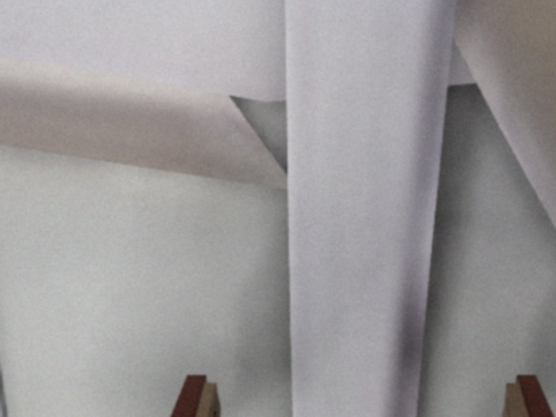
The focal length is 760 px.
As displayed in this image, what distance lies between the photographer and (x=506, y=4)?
0.384 feet

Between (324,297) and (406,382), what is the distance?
0.026 metres

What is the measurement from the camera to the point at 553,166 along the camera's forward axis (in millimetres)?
128

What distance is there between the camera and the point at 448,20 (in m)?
0.115

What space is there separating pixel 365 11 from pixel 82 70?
0.048 meters

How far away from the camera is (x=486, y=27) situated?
0.389ft

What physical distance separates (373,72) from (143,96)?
0.128 feet

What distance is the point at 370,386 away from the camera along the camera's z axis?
14.9 centimetres

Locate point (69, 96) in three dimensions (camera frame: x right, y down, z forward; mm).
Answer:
(-35, -19, 132)

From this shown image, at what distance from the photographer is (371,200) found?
0.130 m

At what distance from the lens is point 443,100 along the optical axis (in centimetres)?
12.1

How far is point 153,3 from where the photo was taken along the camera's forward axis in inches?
4.85

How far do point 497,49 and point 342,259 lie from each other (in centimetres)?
4.5

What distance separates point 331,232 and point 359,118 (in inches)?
0.86

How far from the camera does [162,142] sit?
13.4cm

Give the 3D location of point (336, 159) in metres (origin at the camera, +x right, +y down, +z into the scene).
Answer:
(0.010, -0.008, 0.127)

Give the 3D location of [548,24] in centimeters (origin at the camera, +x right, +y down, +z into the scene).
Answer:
(4.3, -2.9, 11.8)
